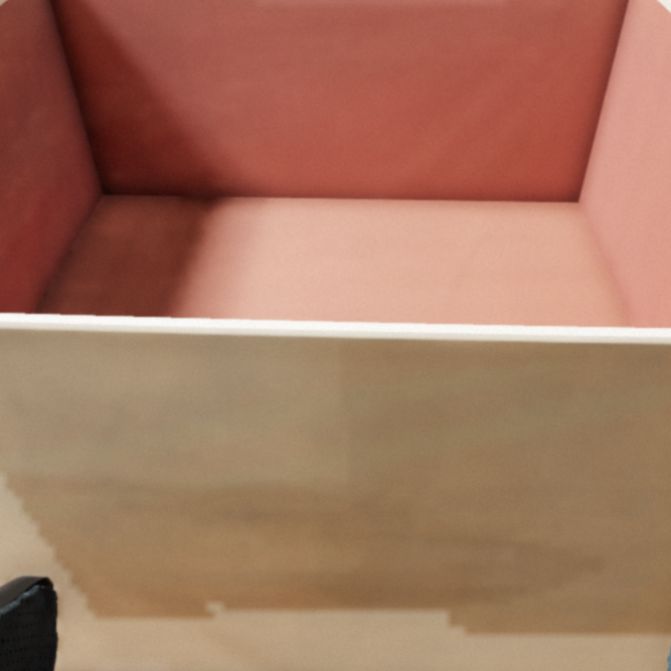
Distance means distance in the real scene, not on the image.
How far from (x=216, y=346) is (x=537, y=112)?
0.21m

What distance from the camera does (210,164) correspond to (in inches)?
10.44

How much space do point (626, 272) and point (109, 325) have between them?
186 millimetres

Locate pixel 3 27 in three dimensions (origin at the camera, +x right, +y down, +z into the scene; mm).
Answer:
(-95, -88, 201)

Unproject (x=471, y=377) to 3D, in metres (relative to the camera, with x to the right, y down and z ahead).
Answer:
(0.015, 0.005, 0.074)

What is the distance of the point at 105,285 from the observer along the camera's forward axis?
9.04 inches

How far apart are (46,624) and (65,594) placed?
1.6cm

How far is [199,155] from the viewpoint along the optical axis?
263 millimetres

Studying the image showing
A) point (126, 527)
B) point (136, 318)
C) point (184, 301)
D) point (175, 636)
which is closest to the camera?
point (136, 318)

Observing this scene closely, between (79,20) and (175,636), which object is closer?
(175,636)

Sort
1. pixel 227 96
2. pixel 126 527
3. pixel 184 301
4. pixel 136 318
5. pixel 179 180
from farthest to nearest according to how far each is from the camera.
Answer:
pixel 179 180 → pixel 227 96 → pixel 184 301 → pixel 126 527 → pixel 136 318

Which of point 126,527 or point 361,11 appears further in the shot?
point 361,11

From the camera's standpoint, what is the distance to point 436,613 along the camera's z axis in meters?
0.11

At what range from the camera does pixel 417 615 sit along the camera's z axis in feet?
0.36

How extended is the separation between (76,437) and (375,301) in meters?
0.15

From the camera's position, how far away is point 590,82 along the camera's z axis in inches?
9.40

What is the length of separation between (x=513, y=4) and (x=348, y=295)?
0.11 meters

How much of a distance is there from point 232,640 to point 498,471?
0.06 m

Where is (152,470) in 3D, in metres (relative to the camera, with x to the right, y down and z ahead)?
(-0.023, 0.017, 0.088)

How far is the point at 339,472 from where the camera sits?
8.7 centimetres

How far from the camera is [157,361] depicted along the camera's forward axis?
0.07 m

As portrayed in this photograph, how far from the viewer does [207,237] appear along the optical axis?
25.1 centimetres
